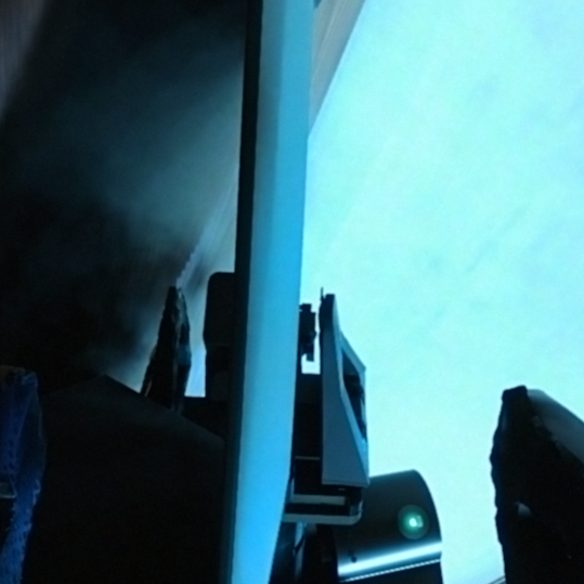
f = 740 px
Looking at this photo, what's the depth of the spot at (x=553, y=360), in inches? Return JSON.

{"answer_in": 21}

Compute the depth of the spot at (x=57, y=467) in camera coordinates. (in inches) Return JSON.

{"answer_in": 7}

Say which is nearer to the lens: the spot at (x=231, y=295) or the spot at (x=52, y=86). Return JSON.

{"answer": "spot at (x=52, y=86)"}

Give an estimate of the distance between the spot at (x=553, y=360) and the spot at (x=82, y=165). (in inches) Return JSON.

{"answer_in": 18}

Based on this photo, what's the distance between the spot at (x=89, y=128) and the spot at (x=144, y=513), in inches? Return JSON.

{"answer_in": 4}

